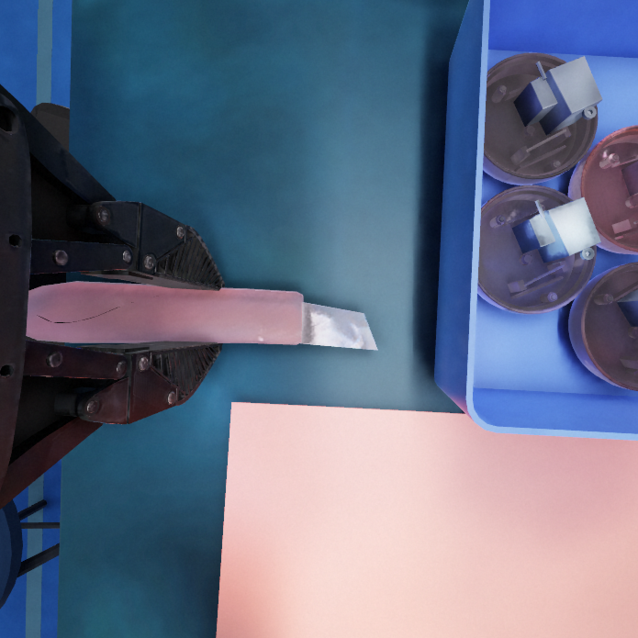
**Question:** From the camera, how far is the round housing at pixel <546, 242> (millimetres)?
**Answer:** 168

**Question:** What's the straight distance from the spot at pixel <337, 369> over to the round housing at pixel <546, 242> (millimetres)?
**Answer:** 122

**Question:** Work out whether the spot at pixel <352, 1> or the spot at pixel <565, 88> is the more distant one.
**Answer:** spot at pixel <352, 1>

